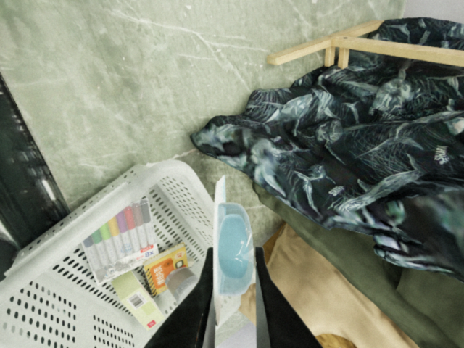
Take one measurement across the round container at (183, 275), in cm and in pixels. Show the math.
Physical size ≈ 4.9 cm
Edges: (169, 289), (191, 269)
Size in pixels = √((191 − 169)² + (289 − 269)²) = 30 px
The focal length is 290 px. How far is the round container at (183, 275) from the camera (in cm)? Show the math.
Depth = focal length × physical size / size in pixels = 290 × 4.9 / 30 = 47.4 cm
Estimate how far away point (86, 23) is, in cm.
30.3
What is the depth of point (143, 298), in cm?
45.8
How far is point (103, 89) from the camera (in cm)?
34.0
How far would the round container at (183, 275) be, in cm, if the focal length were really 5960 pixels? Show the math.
Depth = focal length × physical size / size in pixels = 5960 × 4.9 / 30 = 973.5 cm
